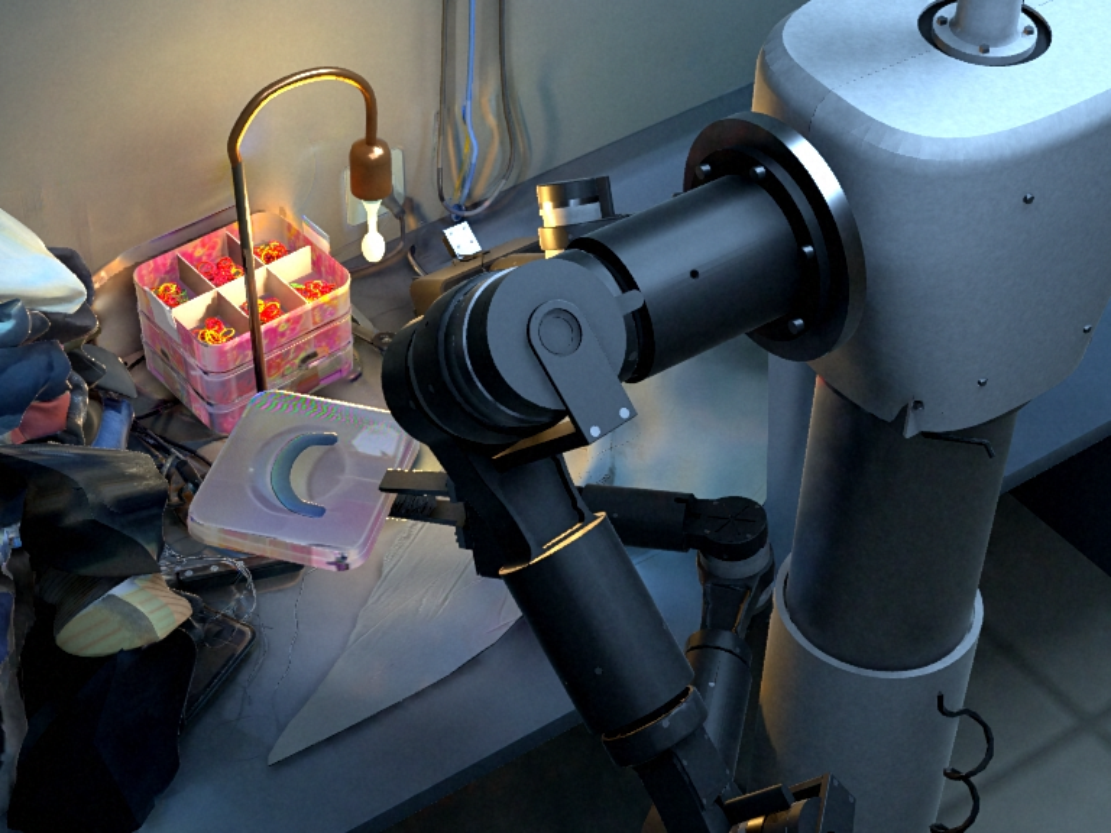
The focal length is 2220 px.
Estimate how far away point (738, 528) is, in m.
1.752
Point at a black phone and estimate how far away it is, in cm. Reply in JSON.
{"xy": [213, 671], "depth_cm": 193.9}
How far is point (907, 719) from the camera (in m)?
1.880
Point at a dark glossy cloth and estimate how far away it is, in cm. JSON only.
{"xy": [64, 525], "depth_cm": 181.8}
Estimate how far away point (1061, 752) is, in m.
2.861
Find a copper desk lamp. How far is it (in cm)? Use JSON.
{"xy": [373, 171], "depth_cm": 197.7}
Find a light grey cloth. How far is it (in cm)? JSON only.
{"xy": [394, 654], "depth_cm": 196.3}
